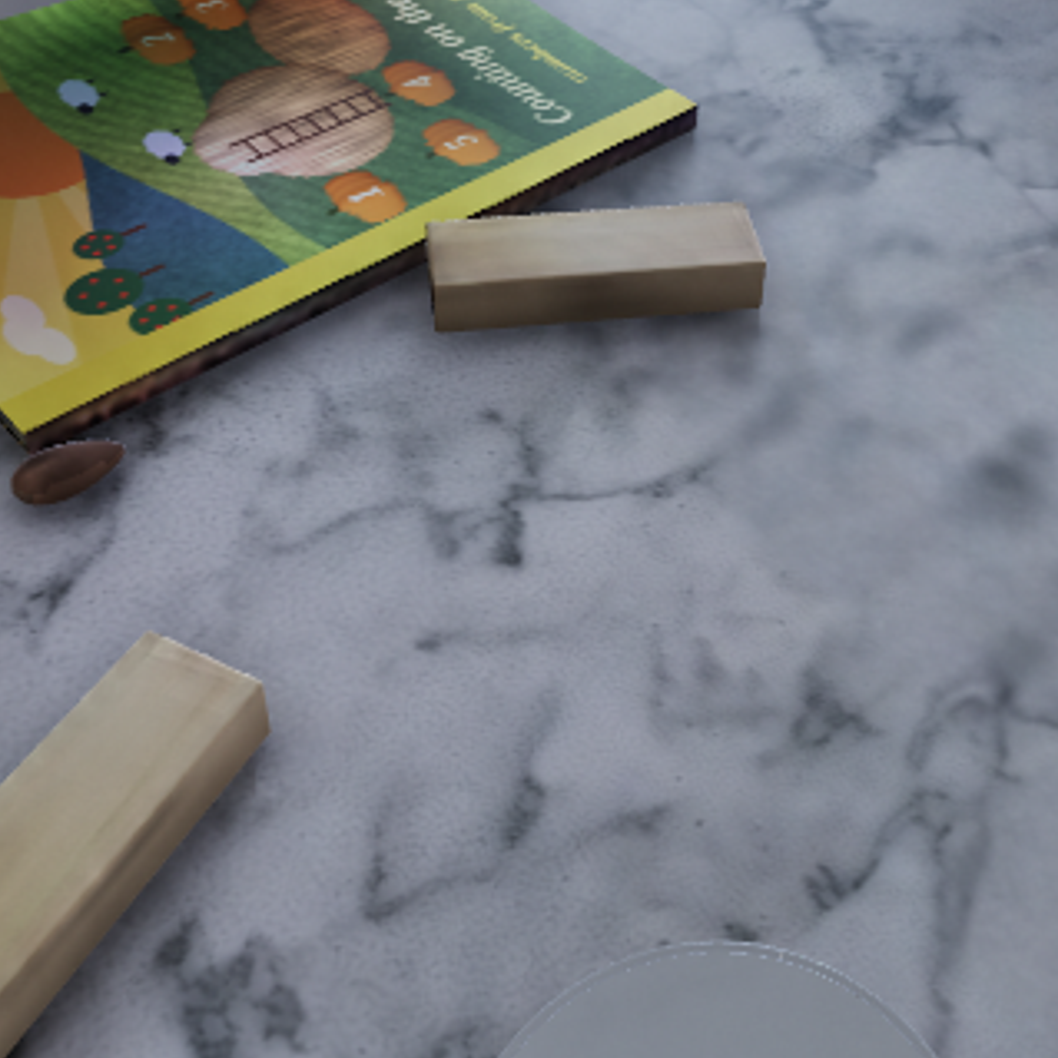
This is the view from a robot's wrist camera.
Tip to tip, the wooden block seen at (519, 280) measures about 3 inches.
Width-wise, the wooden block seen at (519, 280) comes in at 1 inch.
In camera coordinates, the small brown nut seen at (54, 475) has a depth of 12 inches.
